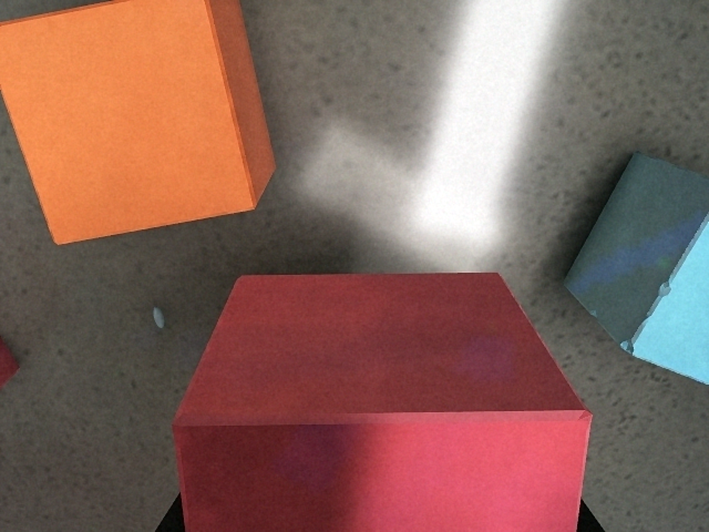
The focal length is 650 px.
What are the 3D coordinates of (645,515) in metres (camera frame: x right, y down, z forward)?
(0.127, 0.109, 0.282)

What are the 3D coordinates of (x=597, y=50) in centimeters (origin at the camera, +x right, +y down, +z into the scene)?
(8.2, -7.2, 21.7)

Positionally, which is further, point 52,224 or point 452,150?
point 452,150

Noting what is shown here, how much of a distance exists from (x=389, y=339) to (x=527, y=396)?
1.02 inches

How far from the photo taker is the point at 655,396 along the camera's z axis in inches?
10.31

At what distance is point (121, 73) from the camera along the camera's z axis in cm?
16.2

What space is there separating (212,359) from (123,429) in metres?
0.182

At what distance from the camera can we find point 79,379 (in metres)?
0.254

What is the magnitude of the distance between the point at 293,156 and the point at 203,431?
15.3cm

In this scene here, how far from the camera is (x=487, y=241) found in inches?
9.39

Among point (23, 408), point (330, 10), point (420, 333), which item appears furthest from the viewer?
point (23, 408)

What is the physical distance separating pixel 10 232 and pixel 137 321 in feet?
0.181

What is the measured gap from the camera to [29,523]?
0.276 m

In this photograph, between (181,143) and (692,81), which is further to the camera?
(692,81)

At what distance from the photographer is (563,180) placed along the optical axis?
9.11 inches

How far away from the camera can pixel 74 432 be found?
0.262m

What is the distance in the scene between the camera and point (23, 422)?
26.0cm
